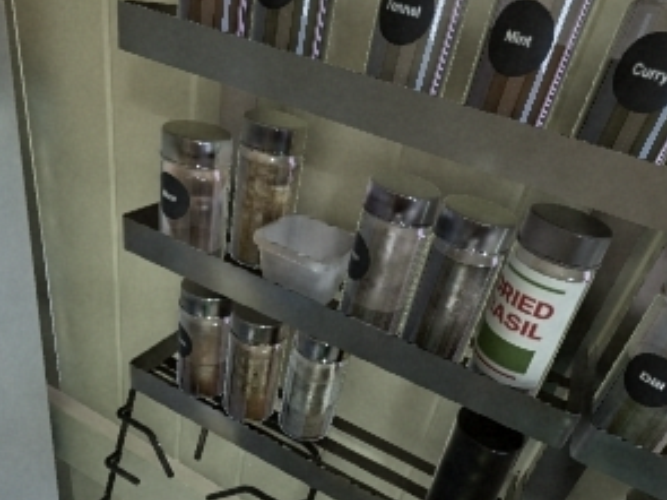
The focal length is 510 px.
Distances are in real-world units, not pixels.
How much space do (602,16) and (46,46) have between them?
0.42 meters

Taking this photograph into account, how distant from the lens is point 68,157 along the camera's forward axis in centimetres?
49.0

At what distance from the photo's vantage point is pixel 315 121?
362 millimetres

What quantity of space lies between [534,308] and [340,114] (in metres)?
0.14

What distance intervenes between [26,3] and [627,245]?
1.593 ft

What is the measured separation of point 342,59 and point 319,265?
13.5 cm

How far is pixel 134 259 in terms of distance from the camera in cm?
49.6

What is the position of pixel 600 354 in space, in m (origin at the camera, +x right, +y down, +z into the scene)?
(0.174, 0.070, 0.318)

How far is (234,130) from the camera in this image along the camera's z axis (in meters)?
0.39

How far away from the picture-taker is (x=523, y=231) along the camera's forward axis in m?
0.26

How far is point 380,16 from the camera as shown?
0.839ft

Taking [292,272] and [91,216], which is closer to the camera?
[292,272]

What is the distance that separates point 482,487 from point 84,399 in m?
0.51

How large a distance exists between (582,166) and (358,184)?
17.1 centimetres

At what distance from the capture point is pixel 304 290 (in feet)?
1.05

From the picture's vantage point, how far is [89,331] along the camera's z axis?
57.1cm

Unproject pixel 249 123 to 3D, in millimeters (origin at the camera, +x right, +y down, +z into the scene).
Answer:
(-50, -75, 331)

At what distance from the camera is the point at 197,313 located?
37.8cm

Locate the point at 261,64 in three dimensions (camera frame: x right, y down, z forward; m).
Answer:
(-0.035, -0.089, 0.269)
